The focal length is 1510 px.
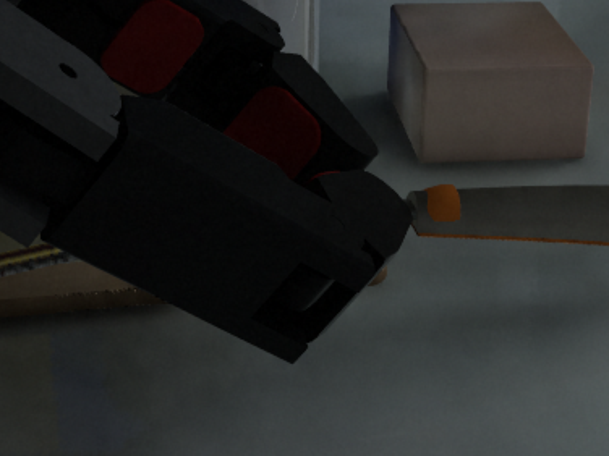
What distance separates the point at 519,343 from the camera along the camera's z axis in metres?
0.536

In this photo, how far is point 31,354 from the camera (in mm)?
524

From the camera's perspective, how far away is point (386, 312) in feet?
1.818

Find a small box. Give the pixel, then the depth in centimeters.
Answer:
(475, 63), 65.8 centimeters

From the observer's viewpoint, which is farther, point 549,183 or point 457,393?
point 549,183

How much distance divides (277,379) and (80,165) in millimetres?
141

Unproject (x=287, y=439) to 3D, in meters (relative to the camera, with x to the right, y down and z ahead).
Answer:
(-0.005, 0.067, 0.481)

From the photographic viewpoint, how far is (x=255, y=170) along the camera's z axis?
0.435m

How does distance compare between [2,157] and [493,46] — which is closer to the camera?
[2,157]

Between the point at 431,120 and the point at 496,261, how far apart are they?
95 millimetres

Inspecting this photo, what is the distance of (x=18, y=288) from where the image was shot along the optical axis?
54.9cm

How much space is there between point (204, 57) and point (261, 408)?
0.414 feet

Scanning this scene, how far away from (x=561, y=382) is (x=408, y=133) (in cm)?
20.8

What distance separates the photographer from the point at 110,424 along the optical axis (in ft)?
1.597

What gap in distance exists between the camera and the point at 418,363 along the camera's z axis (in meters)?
0.523

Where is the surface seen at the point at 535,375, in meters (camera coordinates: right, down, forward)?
(0.079, 0.050, 0.517)

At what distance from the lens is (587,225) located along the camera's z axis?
21.30 inches

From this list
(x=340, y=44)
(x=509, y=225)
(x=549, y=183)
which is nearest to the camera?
(x=509, y=225)
